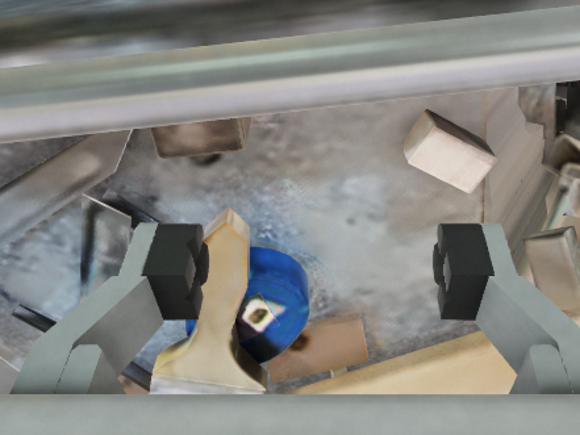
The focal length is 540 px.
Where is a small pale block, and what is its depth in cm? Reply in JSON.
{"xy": [430, 153], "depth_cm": 26.9}
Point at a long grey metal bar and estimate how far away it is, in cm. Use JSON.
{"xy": [534, 19], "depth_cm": 14.2}
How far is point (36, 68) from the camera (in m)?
0.14
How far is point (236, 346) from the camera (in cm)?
30.2
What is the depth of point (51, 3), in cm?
18.2
